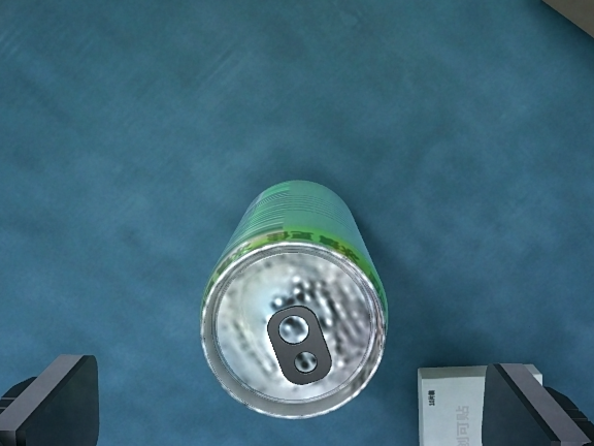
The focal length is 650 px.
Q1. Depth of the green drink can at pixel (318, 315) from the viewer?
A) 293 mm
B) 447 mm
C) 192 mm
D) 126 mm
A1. C)

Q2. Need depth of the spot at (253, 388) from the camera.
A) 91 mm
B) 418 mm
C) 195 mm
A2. C)

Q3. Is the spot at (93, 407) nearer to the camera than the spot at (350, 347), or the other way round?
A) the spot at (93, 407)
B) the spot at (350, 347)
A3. A)

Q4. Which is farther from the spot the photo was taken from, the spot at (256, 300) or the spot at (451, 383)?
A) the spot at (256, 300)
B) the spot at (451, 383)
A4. B)

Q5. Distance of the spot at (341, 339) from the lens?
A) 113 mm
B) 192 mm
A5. B)

